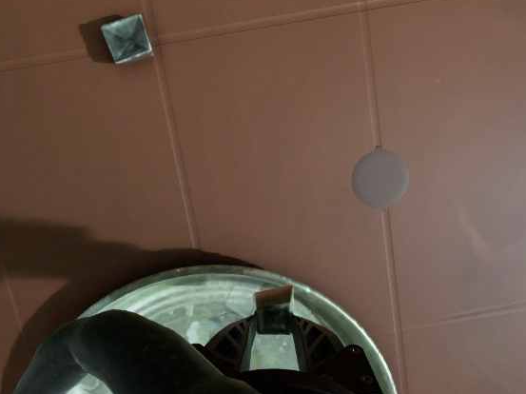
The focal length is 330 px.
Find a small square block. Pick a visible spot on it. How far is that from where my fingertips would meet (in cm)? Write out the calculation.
Where the fingertips would meet: at (274, 313), depth ≈ 20.5 cm
Small square block: at (266, 306), depth ≈ 19.7 cm
Forward = object depth - fingertip depth = 19.7 - 20.5 = -0.8 cm
Right of the fingertips ≈ -0.5 cm
Down from the fingertips ≈ -0.6 cm
Straight-line distance = sqrt(forward^2 + right^2 + down^2) = sqrt((-0.8)^2 + (-0.5)^2 + (-0.6)^2) = 1.1 cm
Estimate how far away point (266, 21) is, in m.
0.235
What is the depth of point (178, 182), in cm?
24.9
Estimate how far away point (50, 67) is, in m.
0.232
